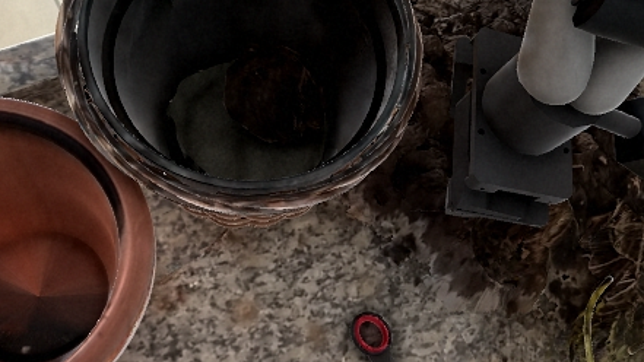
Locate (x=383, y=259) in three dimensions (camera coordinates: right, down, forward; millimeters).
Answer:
(50, 63, 520)

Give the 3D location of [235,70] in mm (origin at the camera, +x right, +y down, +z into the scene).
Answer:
(-62, -81, 481)

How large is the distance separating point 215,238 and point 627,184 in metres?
0.363

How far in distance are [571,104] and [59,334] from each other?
1.204ft

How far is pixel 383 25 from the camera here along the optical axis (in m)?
0.414

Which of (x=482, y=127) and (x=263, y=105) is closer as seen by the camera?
(x=482, y=127)

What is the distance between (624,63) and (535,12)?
5.3cm

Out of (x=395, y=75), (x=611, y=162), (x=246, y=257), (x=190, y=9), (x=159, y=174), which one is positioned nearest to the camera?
(x=159, y=174)

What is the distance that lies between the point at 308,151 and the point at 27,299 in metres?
0.221

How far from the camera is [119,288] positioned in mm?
346

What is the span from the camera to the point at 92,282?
47.8 cm

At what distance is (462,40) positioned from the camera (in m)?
0.411

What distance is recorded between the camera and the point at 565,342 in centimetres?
51.7

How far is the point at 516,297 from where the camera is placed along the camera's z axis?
1.701 feet

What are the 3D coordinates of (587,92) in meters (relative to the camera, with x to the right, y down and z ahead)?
(0.135, -0.045, 0.310)

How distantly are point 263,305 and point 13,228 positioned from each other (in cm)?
17.7

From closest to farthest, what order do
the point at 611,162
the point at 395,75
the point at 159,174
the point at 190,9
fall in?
the point at 159,174, the point at 395,75, the point at 190,9, the point at 611,162

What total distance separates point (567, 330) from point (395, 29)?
0.300 meters

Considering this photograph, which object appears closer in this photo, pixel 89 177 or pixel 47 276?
pixel 89 177

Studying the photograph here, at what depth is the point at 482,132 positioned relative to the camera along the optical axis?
0.362 metres

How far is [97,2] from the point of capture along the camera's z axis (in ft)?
1.243

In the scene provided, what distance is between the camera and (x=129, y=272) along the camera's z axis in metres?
0.349

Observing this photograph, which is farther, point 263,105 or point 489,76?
point 263,105
